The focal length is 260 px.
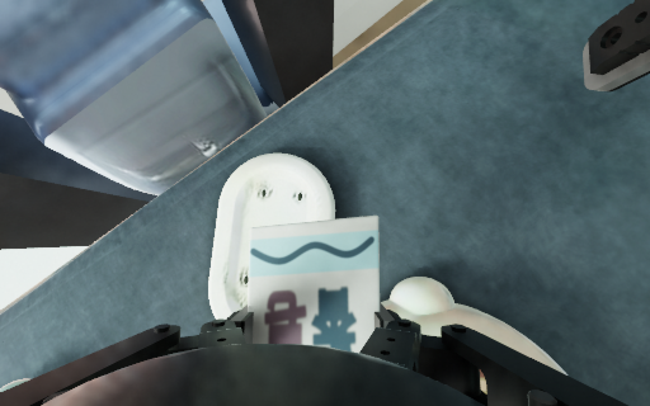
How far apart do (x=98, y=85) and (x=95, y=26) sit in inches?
2.51

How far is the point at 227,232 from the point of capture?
0.227 meters

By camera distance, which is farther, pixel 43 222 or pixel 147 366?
pixel 43 222

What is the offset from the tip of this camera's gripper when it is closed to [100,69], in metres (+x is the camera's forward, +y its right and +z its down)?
(0.175, -0.264, -0.224)

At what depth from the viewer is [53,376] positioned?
6.5 cm

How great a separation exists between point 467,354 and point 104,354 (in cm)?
10.8

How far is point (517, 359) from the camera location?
73 millimetres

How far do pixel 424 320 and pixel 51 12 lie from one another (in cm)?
45.0

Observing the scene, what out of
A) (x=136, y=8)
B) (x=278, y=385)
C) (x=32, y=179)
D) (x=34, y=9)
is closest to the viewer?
(x=278, y=385)

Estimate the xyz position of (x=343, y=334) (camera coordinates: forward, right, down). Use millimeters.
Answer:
(121, 8, 60)

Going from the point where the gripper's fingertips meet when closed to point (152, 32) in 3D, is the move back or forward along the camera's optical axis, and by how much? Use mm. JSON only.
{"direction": "forward", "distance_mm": 181}

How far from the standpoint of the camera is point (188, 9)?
0.328 m

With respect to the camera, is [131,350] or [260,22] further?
[260,22]

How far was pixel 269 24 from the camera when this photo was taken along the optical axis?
39.3cm

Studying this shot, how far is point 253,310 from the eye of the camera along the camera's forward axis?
12.2 cm

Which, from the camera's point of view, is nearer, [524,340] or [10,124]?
[524,340]

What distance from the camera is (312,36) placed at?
0.481 m

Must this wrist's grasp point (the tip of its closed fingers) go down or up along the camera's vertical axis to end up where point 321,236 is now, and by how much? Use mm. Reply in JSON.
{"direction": "up", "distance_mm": 48}

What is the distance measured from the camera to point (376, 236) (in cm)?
12.6

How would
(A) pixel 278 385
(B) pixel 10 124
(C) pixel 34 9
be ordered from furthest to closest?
(B) pixel 10 124, (C) pixel 34 9, (A) pixel 278 385

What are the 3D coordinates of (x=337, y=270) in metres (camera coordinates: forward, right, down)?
(0.124, 0.006, 0.032)

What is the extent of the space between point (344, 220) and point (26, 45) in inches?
15.04

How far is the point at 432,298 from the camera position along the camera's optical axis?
0.206m

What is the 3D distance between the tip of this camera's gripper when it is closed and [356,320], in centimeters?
2.9

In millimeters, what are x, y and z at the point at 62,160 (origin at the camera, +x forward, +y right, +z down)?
(407, -404, -66)

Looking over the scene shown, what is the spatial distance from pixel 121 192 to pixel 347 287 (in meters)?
0.529

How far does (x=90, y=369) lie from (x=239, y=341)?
0.037m
